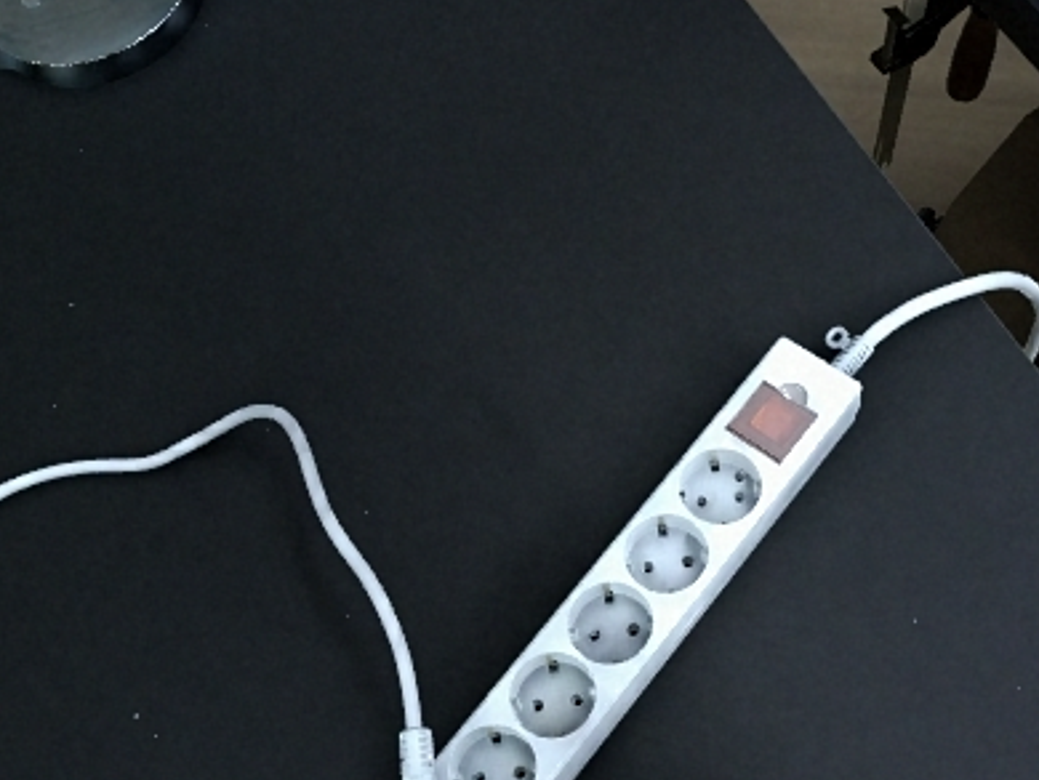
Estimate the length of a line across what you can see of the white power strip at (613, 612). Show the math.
Real span ~ 5.4 cm
Endpoints: (578, 584), (668, 656)
Span in pixels = sqrt((668 - 578)**2 + (656 - 584)**2) = 115 px
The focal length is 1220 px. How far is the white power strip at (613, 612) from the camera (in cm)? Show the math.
Depth = focal length * real span / span in pixels = 1220 * 5.4 / 115 = 57.3 cm
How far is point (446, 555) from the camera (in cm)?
62.4
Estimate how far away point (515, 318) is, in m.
0.67
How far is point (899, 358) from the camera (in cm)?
63.8
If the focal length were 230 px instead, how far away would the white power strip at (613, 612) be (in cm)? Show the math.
Depth = focal length * real span / span in pixels = 230 * 5.4 / 115 = 10.8 cm
